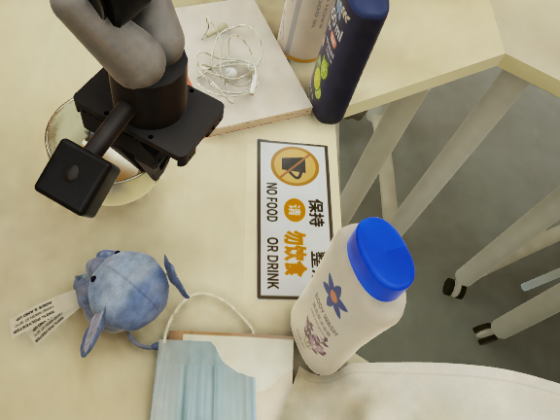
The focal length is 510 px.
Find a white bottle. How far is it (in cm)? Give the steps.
Location: (337, 317)
Endpoints: (315, 272), (369, 340)
Size in pixels = sqrt((369 - 315)^2 + (340 - 272)^2) = 87 px
Physical size ≈ 6.7 cm
Distance = focal length * physical size / size in pixels = 510 * 6.7 / 87 = 39.3 cm
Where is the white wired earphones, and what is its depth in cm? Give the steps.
Location: (221, 27)
Endpoints: (196, 55), (256, 67)
Size in pixels = sqrt((256 - 196)^2 + (67 - 55)^2) = 61 px
Physical size ≈ 7.4 cm
Distance = focal length * physical size / size in pixels = 510 * 7.4 / 61 = 61.9 cm
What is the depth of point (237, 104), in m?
0.616
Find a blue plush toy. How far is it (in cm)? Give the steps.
Location: (130, 297)
Endpoints: (25, 310), (168, 296)
Size in pixels = sqrt((168 - 25)^2 + (310 - 296)^2) = 144 px
Physical size ≈ 12.6 cm
Distance = focal length * physical size / size in pixels = 510 * 12.6 / 144 = 44.6 cm
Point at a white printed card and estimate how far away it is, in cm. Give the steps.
Location: (296, 247)
Endpoints: (245, 215), (332, 216)
Size in pixels = sqrt((332 - 245)^2 + (216 - 215)^2) = 87 px
Physical size ≈ 9.9 cm
Distance = focal length * physical size / size in pixels = 510 * 9.9 / 87 = 58.0 cm
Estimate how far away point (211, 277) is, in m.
0.516
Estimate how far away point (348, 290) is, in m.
0.344
